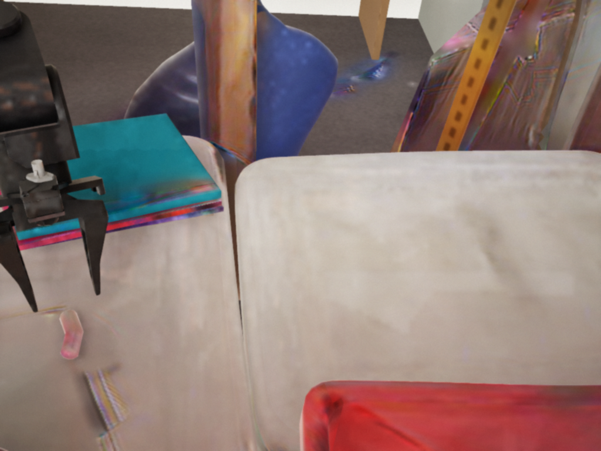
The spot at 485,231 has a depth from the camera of 750mm.
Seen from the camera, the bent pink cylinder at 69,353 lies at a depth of 568mm.
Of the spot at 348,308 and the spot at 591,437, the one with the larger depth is the spot at 348,308.
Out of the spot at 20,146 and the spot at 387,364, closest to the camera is the spot at 20,146.
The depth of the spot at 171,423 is 540mm.
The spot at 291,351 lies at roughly 599mm from the camera.
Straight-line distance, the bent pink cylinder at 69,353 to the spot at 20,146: 184mm.
